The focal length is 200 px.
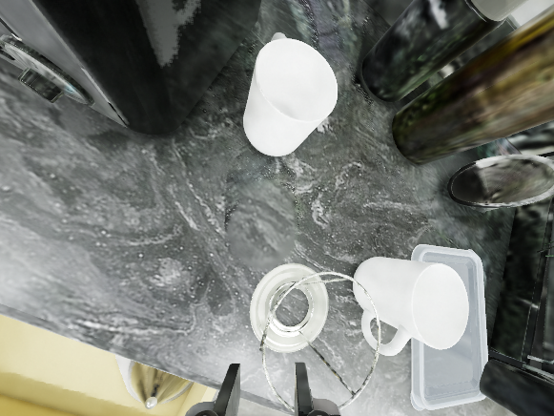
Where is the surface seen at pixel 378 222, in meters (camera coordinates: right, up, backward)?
(0.150, -0.023, -0.289)

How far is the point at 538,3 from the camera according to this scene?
0.276 meters

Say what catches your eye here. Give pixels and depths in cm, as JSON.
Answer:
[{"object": "dark tapered container", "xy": [498, 173], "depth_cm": 34.2}, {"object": "wire stand", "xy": [300, 335], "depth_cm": 23.1}, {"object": "black coffee grinder", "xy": [435, 31], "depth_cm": 22.8}, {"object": "brown canister", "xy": [550, 74], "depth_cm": 17.1}, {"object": "white cup", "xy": [282, 100], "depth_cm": 25.4}]

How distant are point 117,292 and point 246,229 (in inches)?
5.27

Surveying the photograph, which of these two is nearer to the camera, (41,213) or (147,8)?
(147,8)

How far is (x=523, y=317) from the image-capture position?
30.1cm

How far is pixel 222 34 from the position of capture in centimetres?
19.9

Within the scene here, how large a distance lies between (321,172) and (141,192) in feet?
0.701

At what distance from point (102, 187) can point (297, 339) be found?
0.263 metres

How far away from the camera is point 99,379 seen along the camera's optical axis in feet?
0.957

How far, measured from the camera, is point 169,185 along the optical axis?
0.705ft

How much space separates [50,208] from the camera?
18.4 centimetres

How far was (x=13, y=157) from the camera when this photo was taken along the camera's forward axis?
7.15 inches

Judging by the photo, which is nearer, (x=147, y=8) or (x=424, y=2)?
(x=147, y=8)

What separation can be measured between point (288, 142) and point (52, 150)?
8.73 inches

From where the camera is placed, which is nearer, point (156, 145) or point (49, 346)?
point (156, 145)

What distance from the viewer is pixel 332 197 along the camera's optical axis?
272mm

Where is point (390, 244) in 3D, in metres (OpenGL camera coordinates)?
(0.170, -0.055, -0.291)
